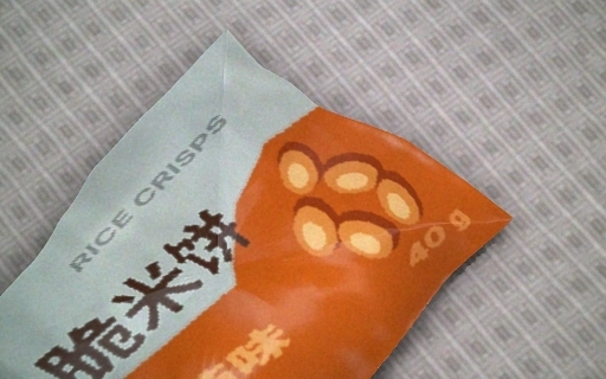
(1) how far away is pixel (26,378) from the camera in this shot
(in metres) No need to be exact. Just the number.
Solution: 0.40
(2) how far away is pixel (485,207) from the camera in this shot
(in metres) No need to be exact. Just the number.
Solution: 0.43
(3) how far away is pixel (285,331) from the camera in this shot
(in metres) No need to be exact. Just the number.
Solution: 0.40
(4) how far away is pixel (356,284) from the camera in this shot
(in metres) No need to be exact. Just the number.
Solution: 0.40
(5) how far away is pixel (255,233) from the camera in this shot
(in metres) No need to be exact. Just the number.
Solution: 0.41
